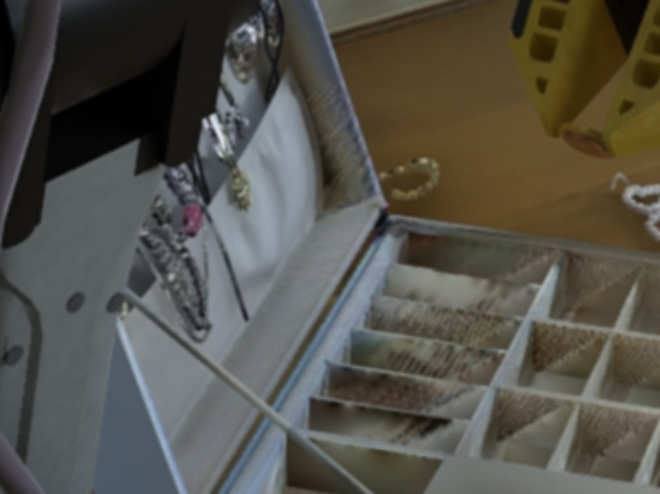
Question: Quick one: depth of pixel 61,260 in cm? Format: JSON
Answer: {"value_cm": 81.2}

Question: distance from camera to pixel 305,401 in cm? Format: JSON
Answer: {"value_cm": 126.5}

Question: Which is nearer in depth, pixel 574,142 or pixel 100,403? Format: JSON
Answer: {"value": "pixel 100,403"}

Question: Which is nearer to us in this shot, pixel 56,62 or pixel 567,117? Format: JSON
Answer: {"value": "pixel 56,62"}

